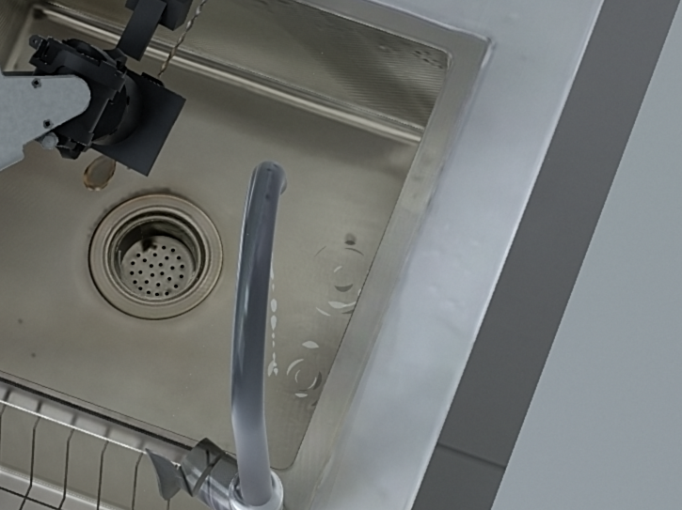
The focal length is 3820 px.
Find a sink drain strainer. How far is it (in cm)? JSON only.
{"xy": [132, 241], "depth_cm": 317.8}
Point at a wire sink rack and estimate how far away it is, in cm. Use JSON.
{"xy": [165, 439], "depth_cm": 289.7}
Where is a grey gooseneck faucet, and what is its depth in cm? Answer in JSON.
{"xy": [231, 488], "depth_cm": 279.1}
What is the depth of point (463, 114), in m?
3.01
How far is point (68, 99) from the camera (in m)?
2.69
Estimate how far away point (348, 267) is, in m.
3.14
